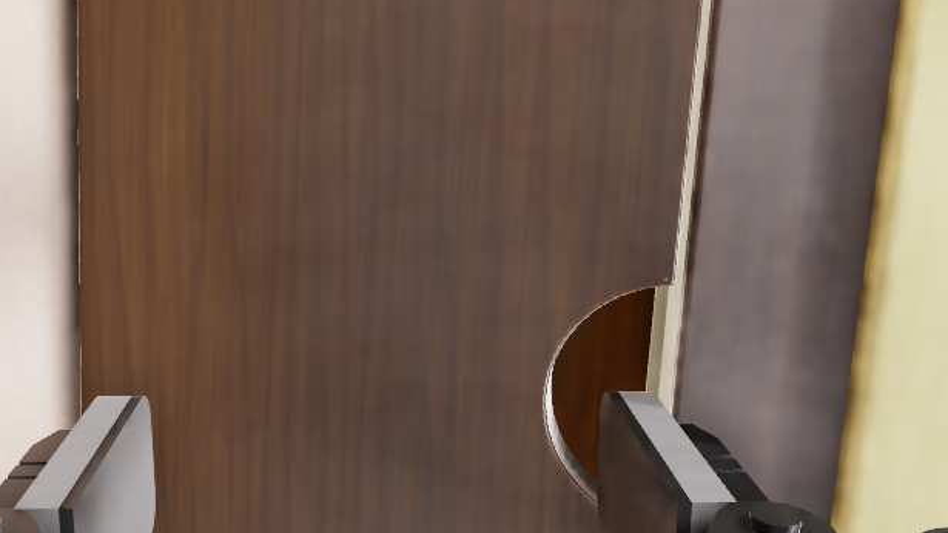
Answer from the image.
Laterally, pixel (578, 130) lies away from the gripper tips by 3.2 centimeters to the right.
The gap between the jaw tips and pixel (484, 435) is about 2.8 centimeters.
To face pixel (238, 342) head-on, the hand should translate 2.5 centimeters to the left and 0.7 centimeters up.
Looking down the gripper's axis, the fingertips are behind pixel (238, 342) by 3.2 centimeters.
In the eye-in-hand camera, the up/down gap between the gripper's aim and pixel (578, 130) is 4.6 centimeters up.
